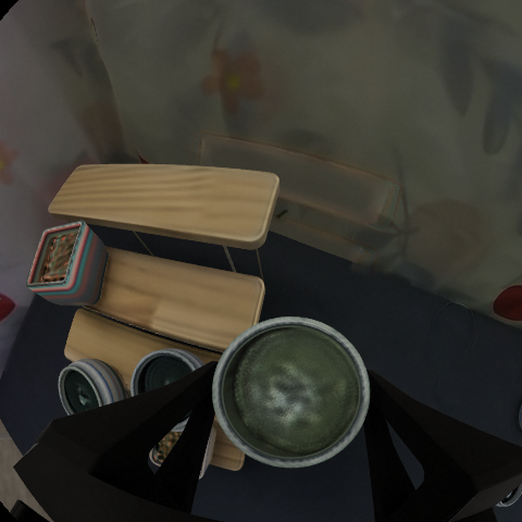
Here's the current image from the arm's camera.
claw alignment to the square striped pot seen at x=66, y=262: 0.165 metres to the left, 0.038 metres up
the square striped pot seen at x=66, y=262 depth estimate: 0.139 metres
